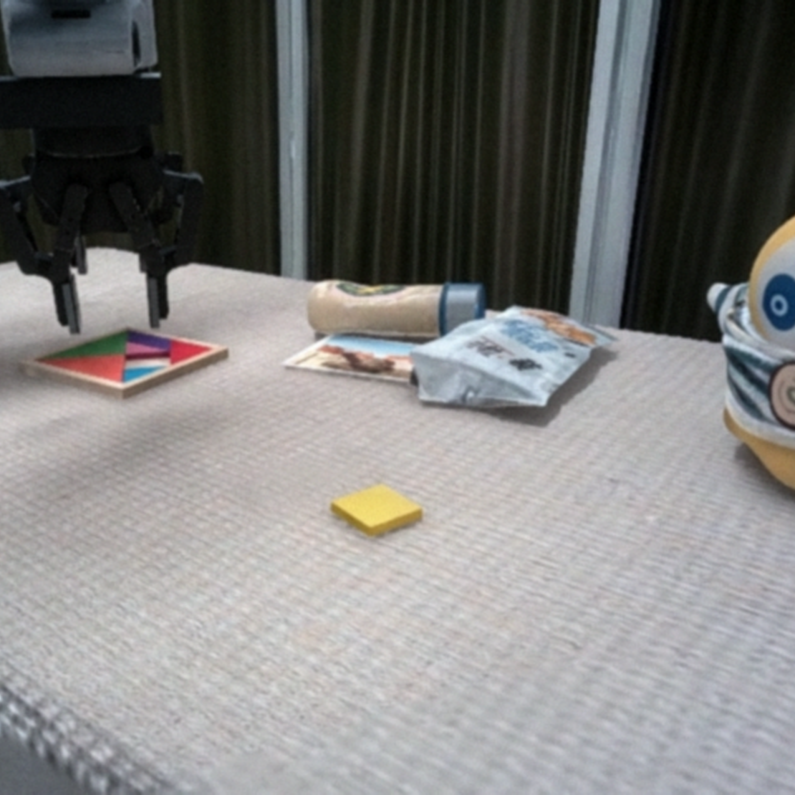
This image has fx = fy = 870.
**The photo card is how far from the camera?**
71.6 cm

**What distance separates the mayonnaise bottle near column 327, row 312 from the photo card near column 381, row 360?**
8.3 cm

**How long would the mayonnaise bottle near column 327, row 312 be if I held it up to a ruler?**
11.7 cm

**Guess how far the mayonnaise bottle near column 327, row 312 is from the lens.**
77.0 cm

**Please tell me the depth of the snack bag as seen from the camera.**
63.2 cm

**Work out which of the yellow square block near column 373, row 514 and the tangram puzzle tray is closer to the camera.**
the yellow square block

